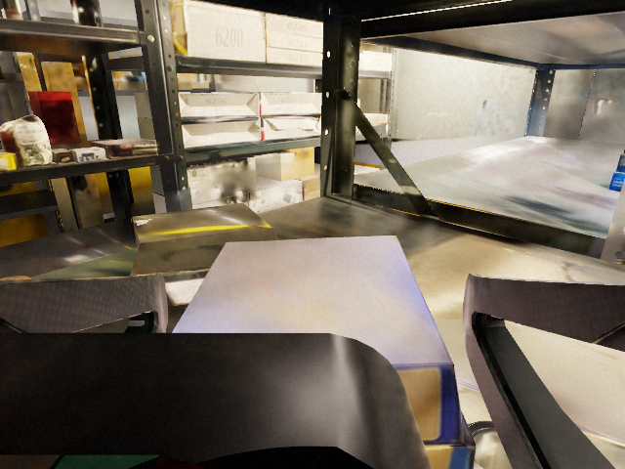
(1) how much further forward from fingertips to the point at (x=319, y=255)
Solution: Along the gripper's pointing direction, the point at (x=319, y=255) lies ahead of the fingertips by 2.6 centimeters.
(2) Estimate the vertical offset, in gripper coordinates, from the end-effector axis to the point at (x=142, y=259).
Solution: In the gripper frame, the vertical correction needed to align with the point at (x=142, y=259) is 3.9 centimeters down.
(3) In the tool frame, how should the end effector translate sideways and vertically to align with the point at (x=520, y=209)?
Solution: To line the gripper up with the point at (x=520, y=209) in its own frame, it should move 25.5 centimeters to the right and 6.1 centimeters down.
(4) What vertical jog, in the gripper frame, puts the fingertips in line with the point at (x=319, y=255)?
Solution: In the gripper's frame, the point at (x=319, y=255) sits relative to its pointing line, up or down, at 0.3 centimeters up.
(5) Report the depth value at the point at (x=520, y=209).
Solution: The point at (x=520, y=209) lies at roughly 47.2 centimeters from the camera.
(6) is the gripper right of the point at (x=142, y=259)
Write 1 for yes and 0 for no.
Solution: 1
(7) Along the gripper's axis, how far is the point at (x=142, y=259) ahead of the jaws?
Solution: The approach-axis offset between the TCP and the point at (x=142, y=259) is 13.3 centimeters.
